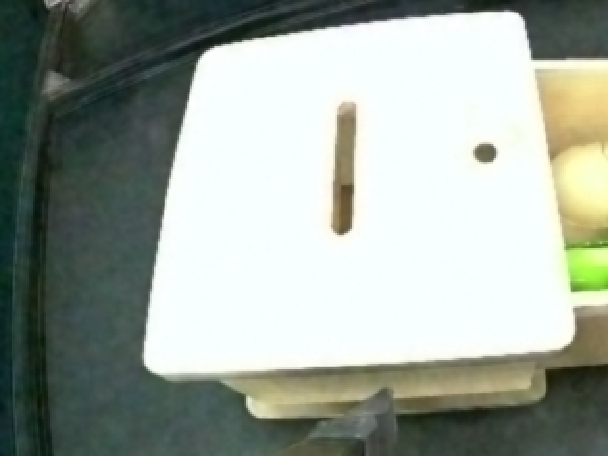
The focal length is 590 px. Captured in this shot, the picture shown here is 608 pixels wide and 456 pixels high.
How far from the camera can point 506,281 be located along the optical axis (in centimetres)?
18.0

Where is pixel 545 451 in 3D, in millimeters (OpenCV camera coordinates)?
(110, 106, 247)

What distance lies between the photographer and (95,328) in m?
0.356

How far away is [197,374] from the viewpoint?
200 mm

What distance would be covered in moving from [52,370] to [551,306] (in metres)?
0.307

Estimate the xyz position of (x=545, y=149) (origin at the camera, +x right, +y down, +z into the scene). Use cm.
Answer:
(8.5, -2.9, 19.9)

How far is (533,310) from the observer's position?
0.173m

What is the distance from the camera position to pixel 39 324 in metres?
0.365

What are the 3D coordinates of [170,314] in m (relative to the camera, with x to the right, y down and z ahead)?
(-0.049, 0.030, 0.212)

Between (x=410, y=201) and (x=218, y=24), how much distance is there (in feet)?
0.931

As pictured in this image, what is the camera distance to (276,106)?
243mm

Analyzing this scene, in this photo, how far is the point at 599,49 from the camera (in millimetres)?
345

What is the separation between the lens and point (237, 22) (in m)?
0.428

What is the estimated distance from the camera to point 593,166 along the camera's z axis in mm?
245
